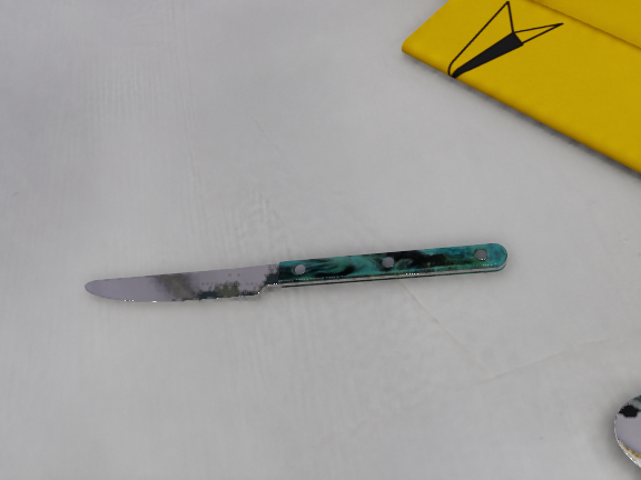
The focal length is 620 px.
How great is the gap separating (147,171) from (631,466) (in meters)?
0.313

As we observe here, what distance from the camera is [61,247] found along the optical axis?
38.3 centimetres

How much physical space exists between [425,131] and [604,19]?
132mm

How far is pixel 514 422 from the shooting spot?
0.268 meters

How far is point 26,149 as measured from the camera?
0.437 metres

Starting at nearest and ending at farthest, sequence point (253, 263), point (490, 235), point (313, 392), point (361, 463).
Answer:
1. point (361, 463)
2. point (313, 392)
3. point (490, 235)
4. point (253, 263)

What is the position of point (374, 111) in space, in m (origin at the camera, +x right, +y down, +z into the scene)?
(0.033, -0.079, 0.380)

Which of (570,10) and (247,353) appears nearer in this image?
(247,353)

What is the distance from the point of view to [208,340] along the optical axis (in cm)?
32.5

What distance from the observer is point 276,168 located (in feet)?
1.231

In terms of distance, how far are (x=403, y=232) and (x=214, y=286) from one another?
10.6cm

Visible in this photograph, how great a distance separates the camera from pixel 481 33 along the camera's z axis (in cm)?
37.8

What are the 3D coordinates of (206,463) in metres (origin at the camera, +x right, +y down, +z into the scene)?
(-0.053, 0.105, 0.292)

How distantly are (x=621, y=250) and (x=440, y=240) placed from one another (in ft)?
0.290

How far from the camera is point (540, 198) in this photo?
0.322 m

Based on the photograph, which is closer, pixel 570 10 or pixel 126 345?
pixel 126 345

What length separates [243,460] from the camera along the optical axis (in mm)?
288
